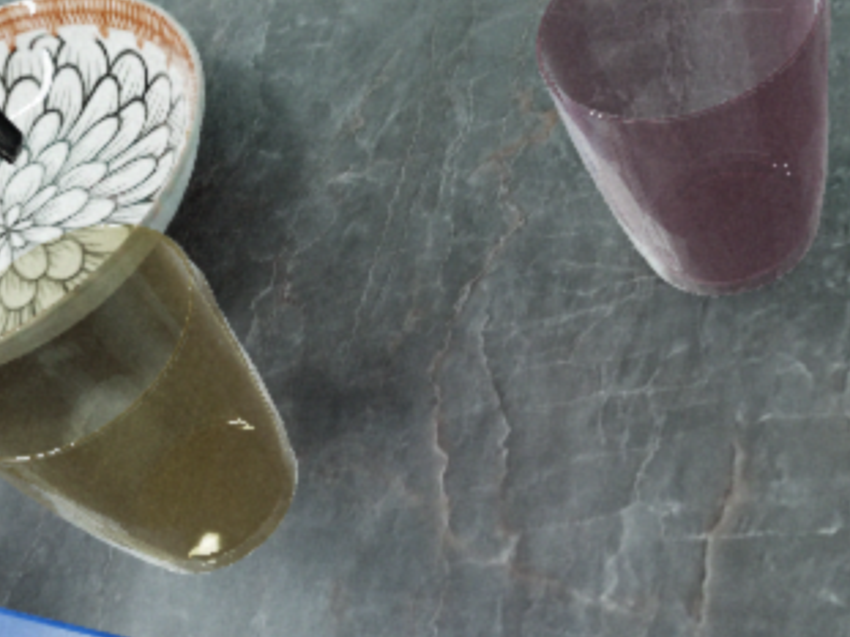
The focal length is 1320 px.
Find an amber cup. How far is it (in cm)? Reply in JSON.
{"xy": [97, 326], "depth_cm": 42.0}
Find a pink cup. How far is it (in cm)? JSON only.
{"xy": [692, 83], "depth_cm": 43.5}
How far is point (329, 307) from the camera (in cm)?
47.9
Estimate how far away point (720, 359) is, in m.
0.417
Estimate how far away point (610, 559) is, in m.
0.391
